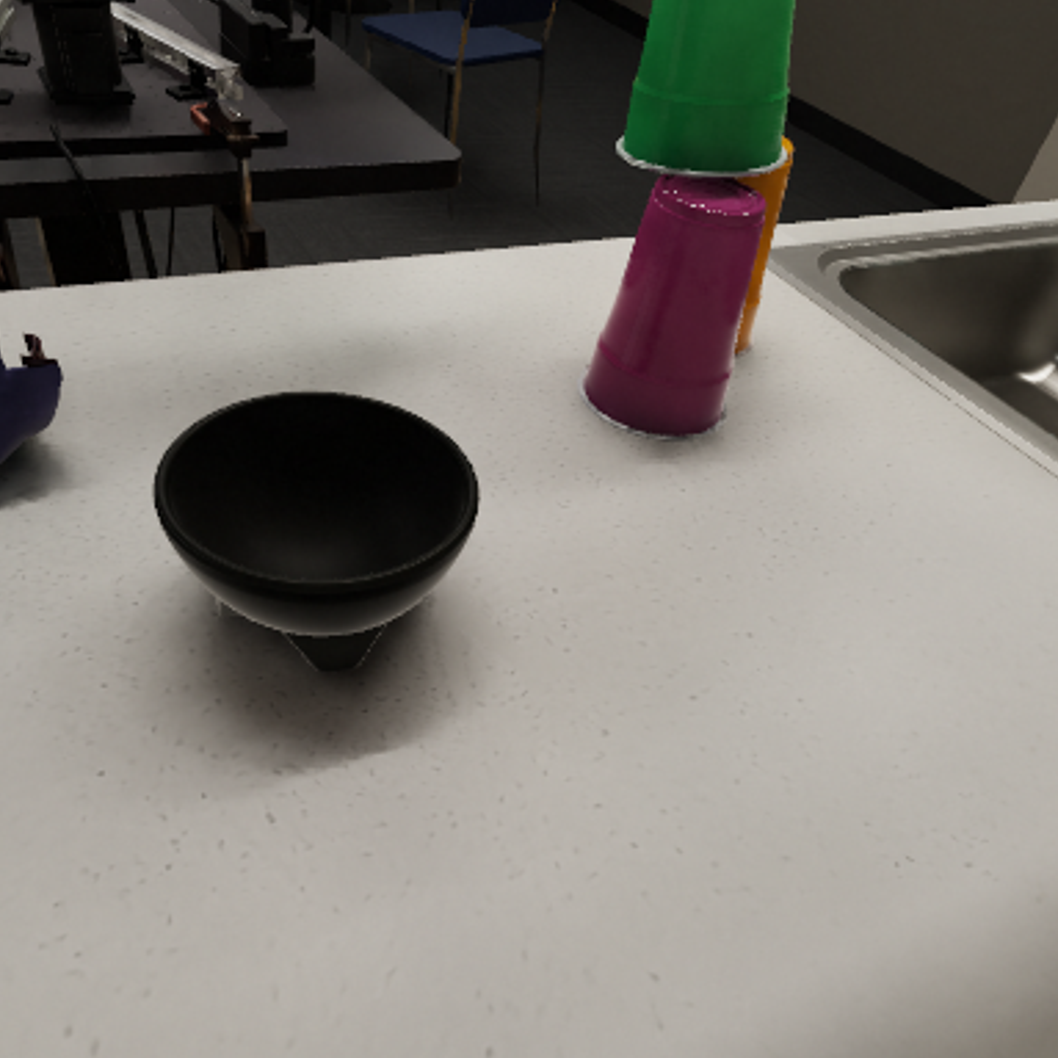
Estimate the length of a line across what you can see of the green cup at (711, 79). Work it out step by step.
Physical size ≈ 7.4 cm
Endpoints: (638, 76), (787, 84)
Apparent size = √((787 − 638)² + (84 − 76)²) = 149 px
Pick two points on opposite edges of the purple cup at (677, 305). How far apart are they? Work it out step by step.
Physical size ≈ 6.7 cm
Endpoints: (616, 294), (739, 318)
Apparent size = √((739 − 616)² + (318 − 294)²) = 125 px
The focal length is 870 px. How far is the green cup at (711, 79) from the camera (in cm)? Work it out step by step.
Distance = focal length × physical size ÷ apparent size = 870 × 7.4 ÷ 149 = 43.2 cm
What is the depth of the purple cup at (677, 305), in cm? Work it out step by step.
Distance = focal length × physical size ÷ apparent size = 870 × 6.7 ÷ 125 = 46.6 cm
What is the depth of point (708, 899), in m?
0.304
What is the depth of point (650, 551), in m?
0.429
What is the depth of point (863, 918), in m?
0.307
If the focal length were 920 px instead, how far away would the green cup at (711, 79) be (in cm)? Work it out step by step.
Distance = focal length × physical size ÷ apparent size = 920 × 7.4 ÷ 149 = 45.7 cm
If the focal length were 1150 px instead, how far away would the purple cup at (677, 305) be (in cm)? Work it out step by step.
Distance = focal length × physical size ÷ apparent size = 1150 × 6.7 ÷ 125 = 61.6 cm
